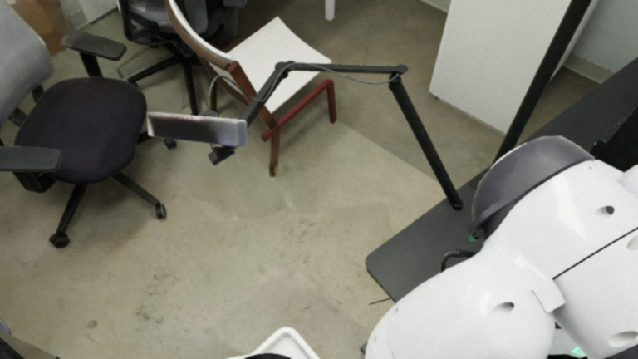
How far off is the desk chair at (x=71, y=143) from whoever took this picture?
approximately 1.83 m
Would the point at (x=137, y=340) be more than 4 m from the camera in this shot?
no
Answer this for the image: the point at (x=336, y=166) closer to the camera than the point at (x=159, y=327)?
no
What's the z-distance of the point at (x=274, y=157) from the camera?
approximately 2.09 m
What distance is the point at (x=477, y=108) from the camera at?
approximately 2.30 m
